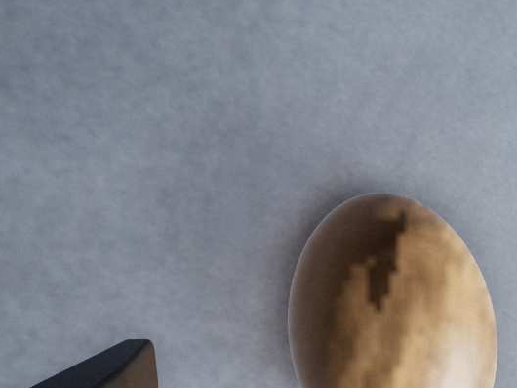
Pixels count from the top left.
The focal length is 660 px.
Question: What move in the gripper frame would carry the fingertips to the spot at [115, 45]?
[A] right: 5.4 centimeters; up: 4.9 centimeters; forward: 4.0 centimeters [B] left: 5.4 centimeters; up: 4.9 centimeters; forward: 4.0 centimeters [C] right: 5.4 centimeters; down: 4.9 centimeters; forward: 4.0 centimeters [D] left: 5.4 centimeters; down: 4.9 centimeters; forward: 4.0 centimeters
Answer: B

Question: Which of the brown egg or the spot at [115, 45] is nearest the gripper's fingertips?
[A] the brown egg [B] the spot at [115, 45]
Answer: A

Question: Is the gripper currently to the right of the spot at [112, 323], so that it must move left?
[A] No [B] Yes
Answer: B

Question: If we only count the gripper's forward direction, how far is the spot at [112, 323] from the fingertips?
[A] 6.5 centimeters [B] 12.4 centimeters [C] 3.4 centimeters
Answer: C

